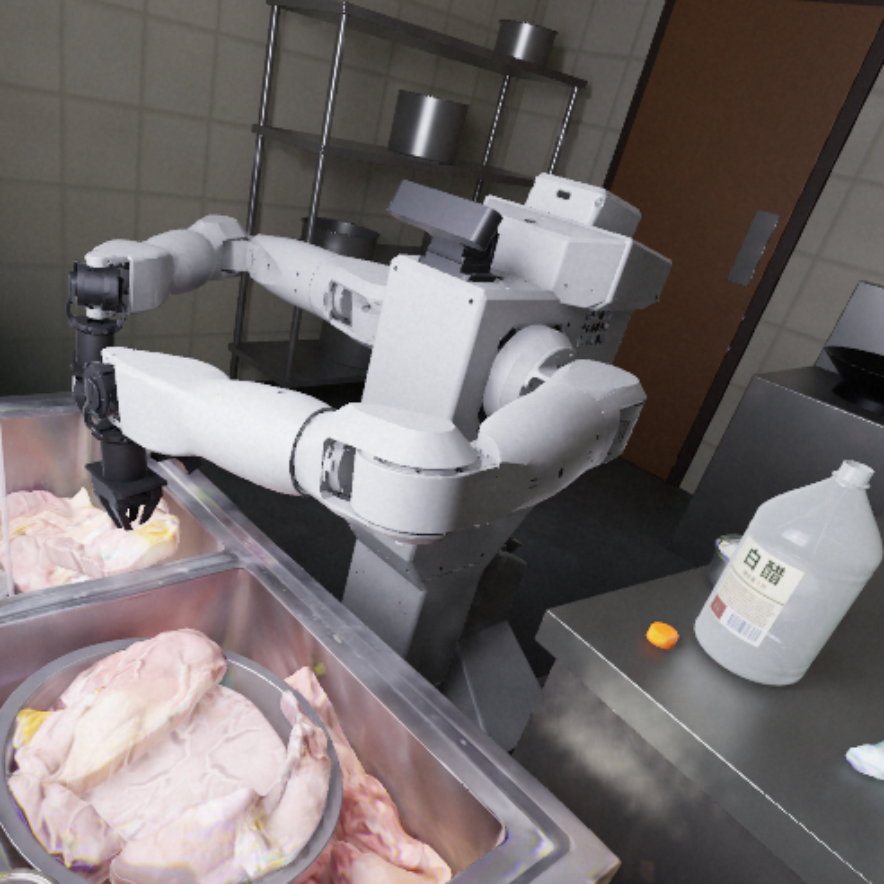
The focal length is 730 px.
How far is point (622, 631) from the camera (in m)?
1.069
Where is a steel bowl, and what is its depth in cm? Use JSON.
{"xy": [248, 676], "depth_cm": 92.7}
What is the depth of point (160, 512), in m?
1.033
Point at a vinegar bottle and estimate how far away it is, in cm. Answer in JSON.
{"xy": [755, 597], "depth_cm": 97.4}
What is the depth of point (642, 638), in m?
1.063
